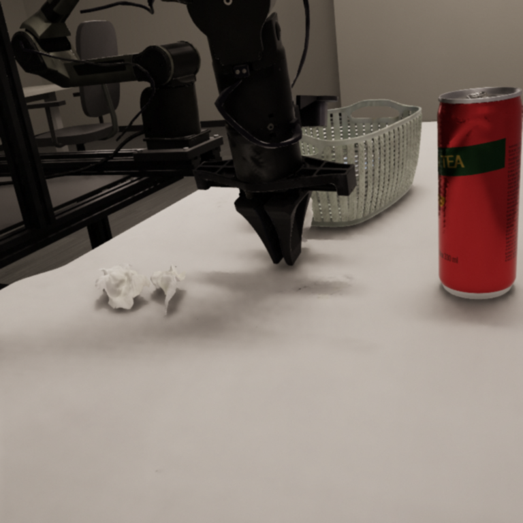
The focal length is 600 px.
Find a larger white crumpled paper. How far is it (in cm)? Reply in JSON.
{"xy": [114, 280], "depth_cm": 53.0}
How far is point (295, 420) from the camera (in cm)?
34.1
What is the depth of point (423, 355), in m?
0.39
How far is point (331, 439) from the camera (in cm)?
32.1
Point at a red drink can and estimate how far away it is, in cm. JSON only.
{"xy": [473, 173], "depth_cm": 41.4}
